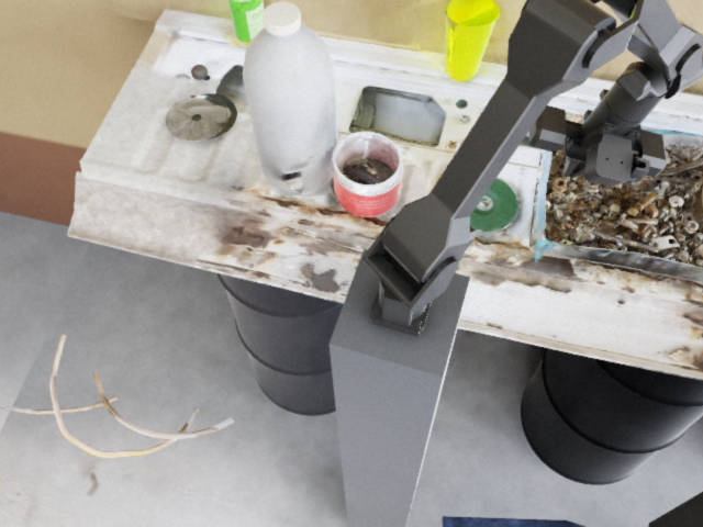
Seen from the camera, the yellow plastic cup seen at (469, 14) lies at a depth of 114.0 centimetres.
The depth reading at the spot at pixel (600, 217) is 104.5 centimetres.
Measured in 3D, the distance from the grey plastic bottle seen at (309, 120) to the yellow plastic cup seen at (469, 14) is 37.3 centimetres.
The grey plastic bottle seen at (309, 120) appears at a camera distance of 94.7 centimetres.
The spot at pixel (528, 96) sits 65.4 centimetres from the camera.
